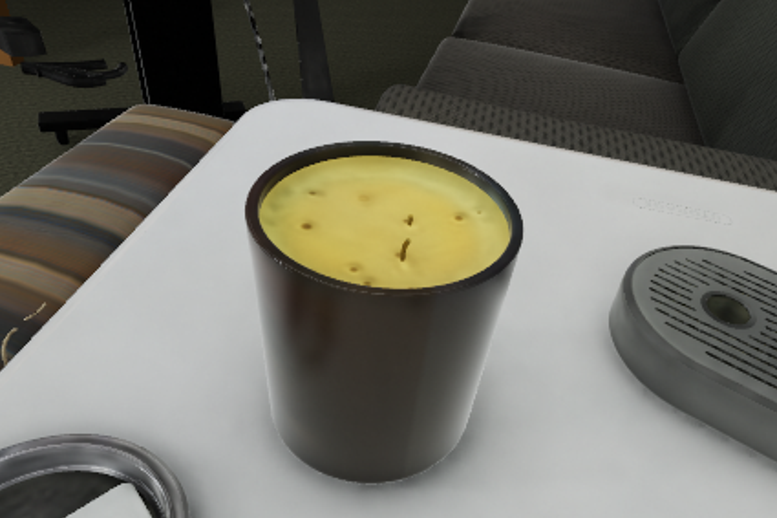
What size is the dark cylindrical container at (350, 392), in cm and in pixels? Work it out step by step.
Real size ≈ 12.9 cm
Opposite edges: (383, 140), (383, 483)
Apparent size = 483 - 140 = 343 px
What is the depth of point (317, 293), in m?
0.17
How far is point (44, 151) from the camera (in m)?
1.55
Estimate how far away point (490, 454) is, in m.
0.26
